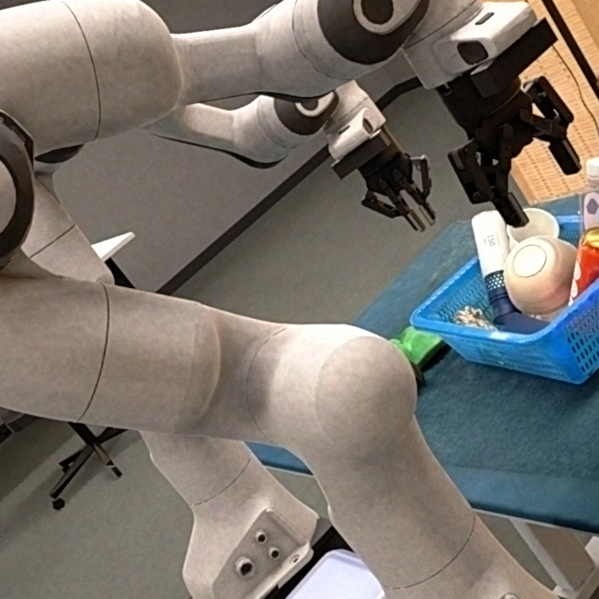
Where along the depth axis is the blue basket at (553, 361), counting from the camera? 123.5 centimeters
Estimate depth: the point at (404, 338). 165.3 centimeters
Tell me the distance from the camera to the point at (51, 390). 72.4 centimeters
